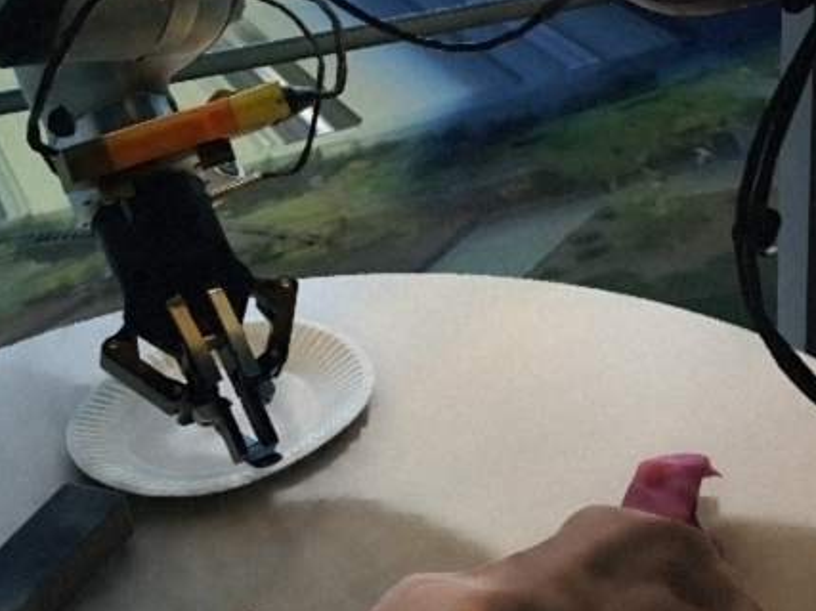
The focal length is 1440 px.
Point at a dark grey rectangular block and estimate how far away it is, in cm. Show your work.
Pixel: (102, 518)
Edges: (11, 534), (74, 597)
Apparent size = sqrt((74 - 11)^2 + (597 - 534)^2) = 89 px
Physical size ≈ 5.9 cm
Distance = focal length * physical size / apparent size = 1440 * 5.9 / 89 = 95.5 cm
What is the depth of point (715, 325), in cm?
101.0
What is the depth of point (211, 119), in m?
0.823
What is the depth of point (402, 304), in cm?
112.4
